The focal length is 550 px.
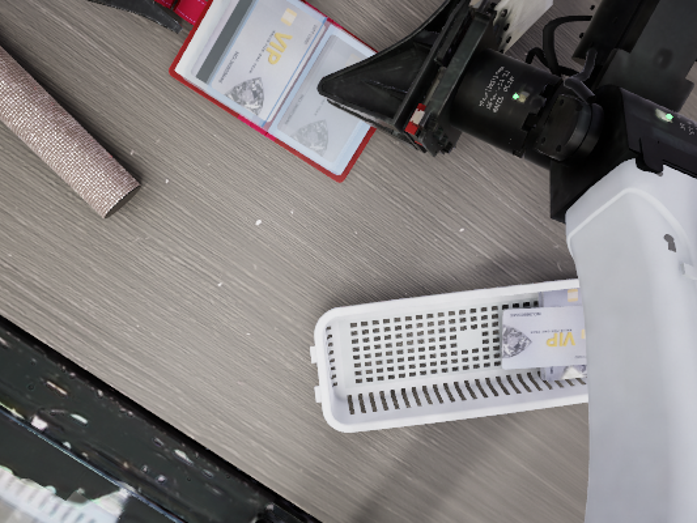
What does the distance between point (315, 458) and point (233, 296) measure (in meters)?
0.168

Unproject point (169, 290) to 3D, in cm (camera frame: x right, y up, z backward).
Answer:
(-15.1, -2.5, -46.4)

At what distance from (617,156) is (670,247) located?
0.170 feet

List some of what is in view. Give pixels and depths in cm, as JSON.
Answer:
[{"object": "white plastic basket", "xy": [345, 377], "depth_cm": 48.8}, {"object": "red card holder", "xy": [260, 35], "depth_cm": 42.4}]

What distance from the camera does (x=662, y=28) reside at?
0.983 ft

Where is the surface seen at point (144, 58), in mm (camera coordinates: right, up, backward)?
(-159, 159, -430)

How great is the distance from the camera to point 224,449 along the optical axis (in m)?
0.493

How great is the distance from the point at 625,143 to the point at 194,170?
1.048ft

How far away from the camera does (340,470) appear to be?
507 mm

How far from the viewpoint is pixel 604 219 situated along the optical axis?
0.832 feet

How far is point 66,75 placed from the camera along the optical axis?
42.6 cm

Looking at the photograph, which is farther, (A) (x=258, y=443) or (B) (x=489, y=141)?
(A) (x=258, y=443)

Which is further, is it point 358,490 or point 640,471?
point 358,490

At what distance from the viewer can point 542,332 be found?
0.482 meters

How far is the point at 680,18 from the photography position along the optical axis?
11.74 inches

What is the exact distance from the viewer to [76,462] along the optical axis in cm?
47.7

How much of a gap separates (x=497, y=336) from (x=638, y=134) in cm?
27.0

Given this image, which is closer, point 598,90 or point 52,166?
point 598,90
